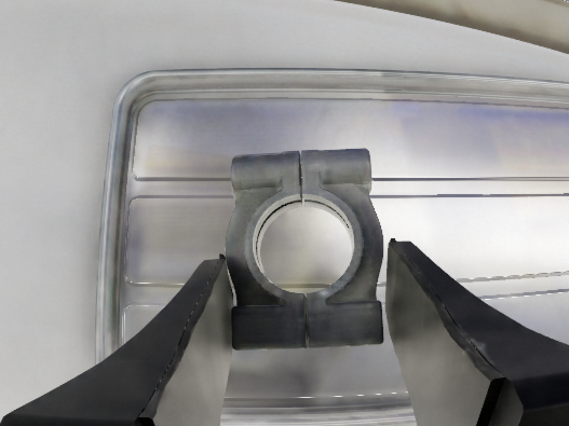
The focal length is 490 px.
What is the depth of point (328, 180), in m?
0.126
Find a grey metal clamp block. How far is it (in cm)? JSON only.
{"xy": [328, 181], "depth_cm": 12.6}
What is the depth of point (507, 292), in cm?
19.4
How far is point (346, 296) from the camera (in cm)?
11.8
